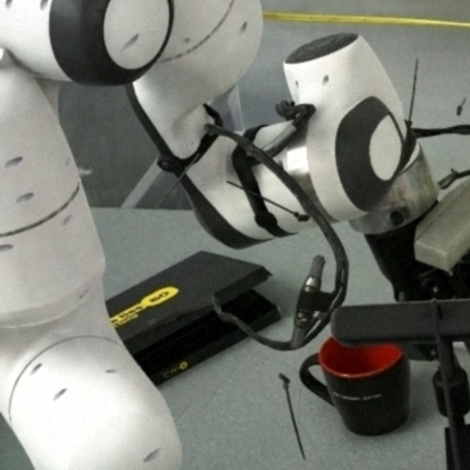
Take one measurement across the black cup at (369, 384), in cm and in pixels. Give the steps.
True size ≈ 11.3 cm
Endpoints: (326, 340), (405, 421)
Apparent size = √((405 - 326)² + (421 - 340)²) = 113 px
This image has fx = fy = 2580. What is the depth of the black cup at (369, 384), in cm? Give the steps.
Depth = focal length × true size / apparent size = 2580 × 11.3 / 113 = 258.0 cm
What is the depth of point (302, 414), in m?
2.629
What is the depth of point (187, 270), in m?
2.839
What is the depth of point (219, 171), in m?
2.210
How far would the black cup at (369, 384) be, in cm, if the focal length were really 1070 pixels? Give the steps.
Depth = focal length × true size / apparent size = 1070 × 11.3 / 113 = 107.0 cm
